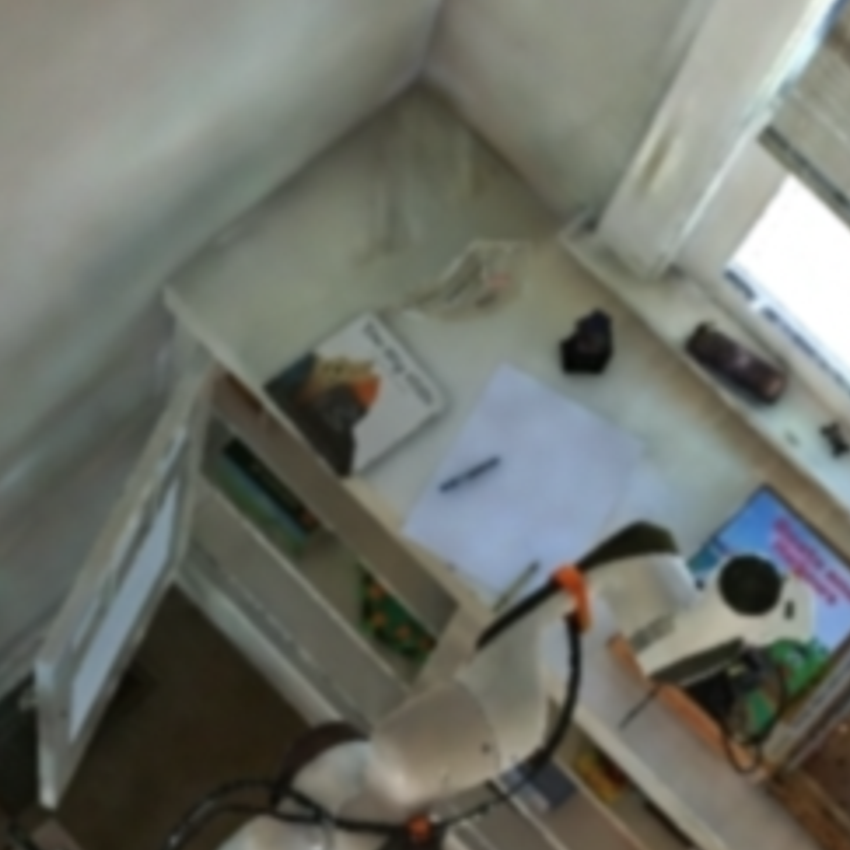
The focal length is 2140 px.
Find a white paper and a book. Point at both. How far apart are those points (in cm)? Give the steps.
White paper: at (582, 484), depth: about 275.4 cm
Book: at (351, 400), depth: about 273.0 cm
Difference across the image: about 31.4 cm
Depth difference = 275.4 - 273.0 = 2.4 cm
Total distance = sqrt(difference across the image^2 + depth difference^2) = sqrt(31.4^2 + 2.4^2) = 31.5 cm
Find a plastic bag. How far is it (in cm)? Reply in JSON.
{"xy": [491, 260], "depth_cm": 278.4}
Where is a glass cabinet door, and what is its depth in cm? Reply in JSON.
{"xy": [110, 641], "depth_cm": 330.6}
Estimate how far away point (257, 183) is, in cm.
275.1
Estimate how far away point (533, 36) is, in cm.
265.0
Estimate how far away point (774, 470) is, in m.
2.808
